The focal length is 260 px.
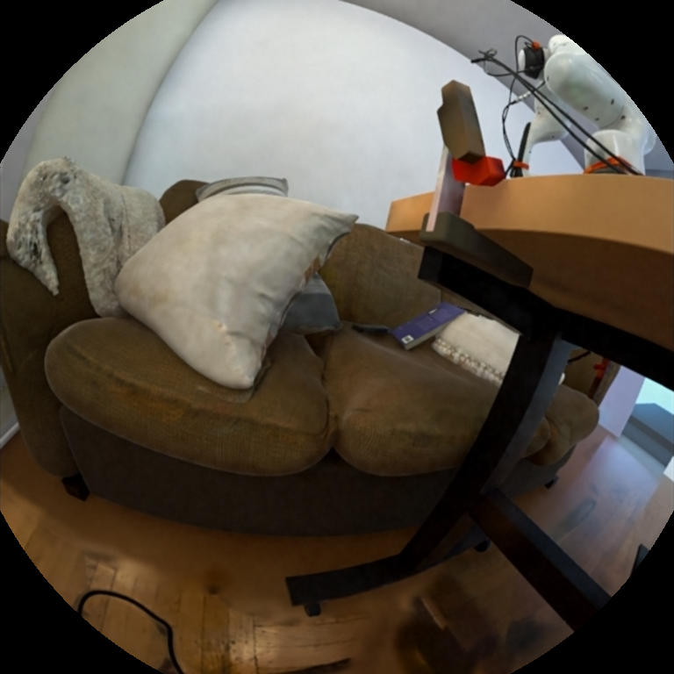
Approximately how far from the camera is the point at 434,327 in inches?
30.23

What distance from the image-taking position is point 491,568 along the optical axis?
17.96 inches

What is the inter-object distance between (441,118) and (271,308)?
1.161 ft

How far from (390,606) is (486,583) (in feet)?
0.991

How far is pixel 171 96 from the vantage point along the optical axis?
0.728m

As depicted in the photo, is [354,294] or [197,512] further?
[354,294]

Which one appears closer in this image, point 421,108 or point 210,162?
point 210,162

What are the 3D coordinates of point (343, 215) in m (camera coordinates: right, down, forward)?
(0.014, -0.263, 0.524)

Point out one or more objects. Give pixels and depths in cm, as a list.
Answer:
- cream pillow [271,249]: 40.5 cm
- cream fleece blanket [107,206]: 35.1 cm
- purple book [414,330]: 82.5 cm

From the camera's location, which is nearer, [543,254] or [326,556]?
[543,254]

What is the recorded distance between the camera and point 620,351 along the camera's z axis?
0.600ft

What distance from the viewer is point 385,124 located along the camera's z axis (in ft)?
3.452

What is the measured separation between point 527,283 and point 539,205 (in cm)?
8.4

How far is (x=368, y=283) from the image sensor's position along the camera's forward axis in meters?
0.890

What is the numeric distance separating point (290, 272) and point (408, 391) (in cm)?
27.8

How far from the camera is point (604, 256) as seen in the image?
0.223ft

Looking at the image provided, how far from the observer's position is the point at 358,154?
1085 millimetres

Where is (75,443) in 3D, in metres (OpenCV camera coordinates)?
(-0.538, 0.219, 0.308)
